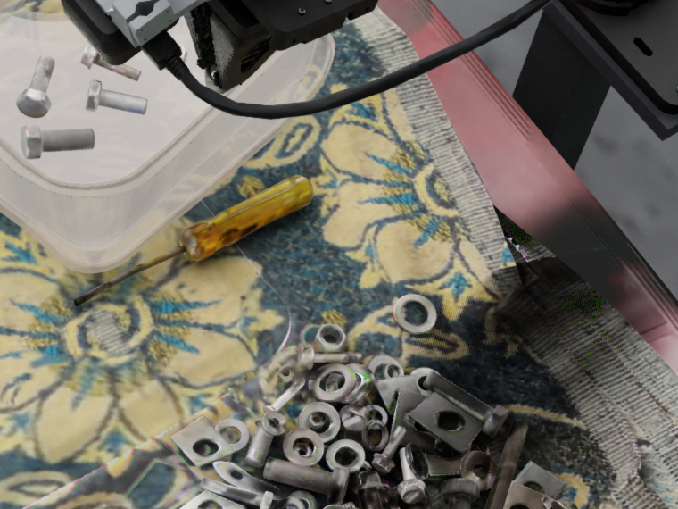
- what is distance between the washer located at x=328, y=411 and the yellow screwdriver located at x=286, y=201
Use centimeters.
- 12.7 cm
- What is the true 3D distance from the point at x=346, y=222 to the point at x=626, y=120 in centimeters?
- 109.7 cm
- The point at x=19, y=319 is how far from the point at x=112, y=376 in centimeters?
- 5.9 cm
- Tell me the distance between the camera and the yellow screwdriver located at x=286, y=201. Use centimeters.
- 108.9 cm
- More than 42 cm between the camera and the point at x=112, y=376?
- yes
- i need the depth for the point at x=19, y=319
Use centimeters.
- 104.4 cm
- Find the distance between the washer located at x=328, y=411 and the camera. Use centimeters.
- 103.2 cm
